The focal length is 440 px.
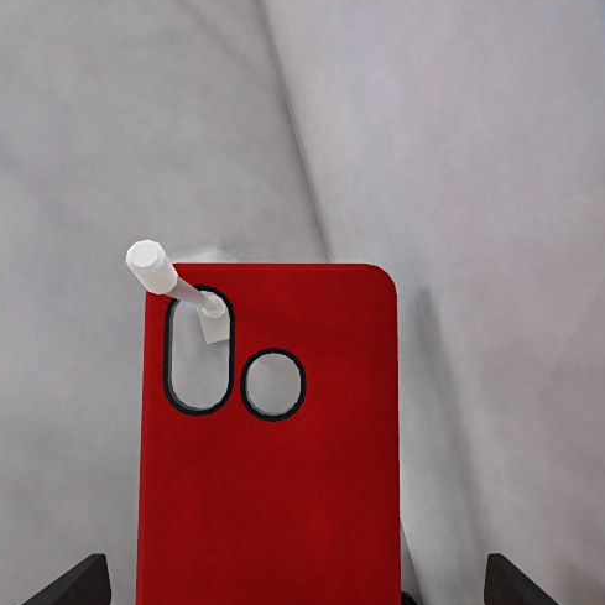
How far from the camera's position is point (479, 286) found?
0.378 feet

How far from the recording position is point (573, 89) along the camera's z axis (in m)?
0.072

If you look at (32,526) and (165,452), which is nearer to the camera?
(165,452)

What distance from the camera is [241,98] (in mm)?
245

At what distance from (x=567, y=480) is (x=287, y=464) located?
72 mm

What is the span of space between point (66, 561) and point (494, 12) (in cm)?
27.3

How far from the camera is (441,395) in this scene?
15.6cm

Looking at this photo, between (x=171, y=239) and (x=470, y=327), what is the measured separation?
166mm

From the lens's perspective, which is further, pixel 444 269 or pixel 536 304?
pixel 444 269

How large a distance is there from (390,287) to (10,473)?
20.3 centimetres

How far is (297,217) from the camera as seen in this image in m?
0.248

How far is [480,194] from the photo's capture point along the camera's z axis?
104mm

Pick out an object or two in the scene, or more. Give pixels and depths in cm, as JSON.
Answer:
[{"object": "red phone case", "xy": [302, 590], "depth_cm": 12.9}]

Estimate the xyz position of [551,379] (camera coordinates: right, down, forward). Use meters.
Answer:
(0.056, 0.017, 0.098)

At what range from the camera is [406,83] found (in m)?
0.122

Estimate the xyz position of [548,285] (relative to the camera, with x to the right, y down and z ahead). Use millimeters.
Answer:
(52, -4, 91)

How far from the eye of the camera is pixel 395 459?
5.24 inches

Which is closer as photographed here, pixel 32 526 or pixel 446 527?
pixel 446 527
